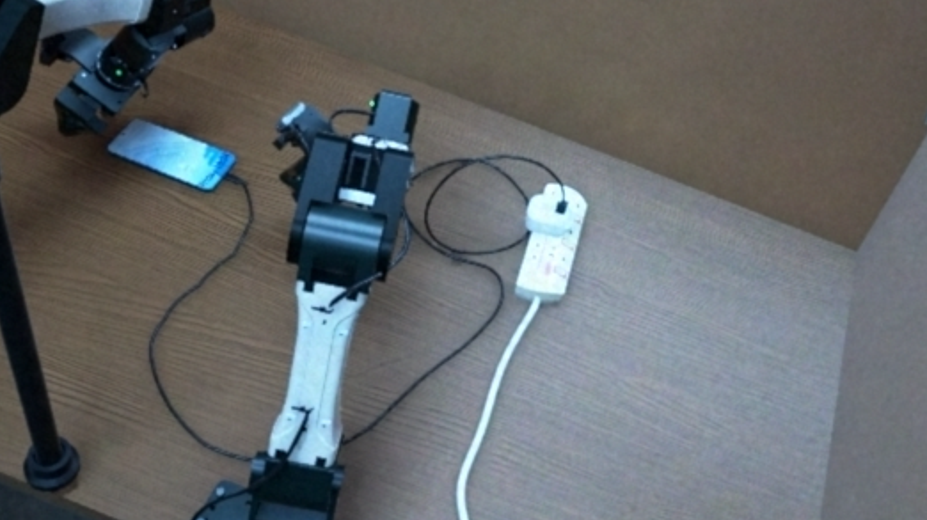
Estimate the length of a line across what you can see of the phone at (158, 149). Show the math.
Physical span ≈ 15.7 cm
Endpoints: (119, 134), (224, 175)
Apparent span = √((224 - 119)² + (175 - 134)²) = 113 px
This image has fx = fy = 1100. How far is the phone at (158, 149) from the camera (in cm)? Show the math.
Depth = focal length · physical span / apparent span = 1100 · 15.7 / 113 = 152.8 cm
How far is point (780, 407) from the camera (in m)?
1.455
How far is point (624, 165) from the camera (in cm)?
171.1
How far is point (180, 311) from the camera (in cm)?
134.9
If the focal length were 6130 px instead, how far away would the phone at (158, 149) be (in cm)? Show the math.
Depth = focal length · physical span / apparent span = 6130 · 15.7 / 113 = 851.7 cm
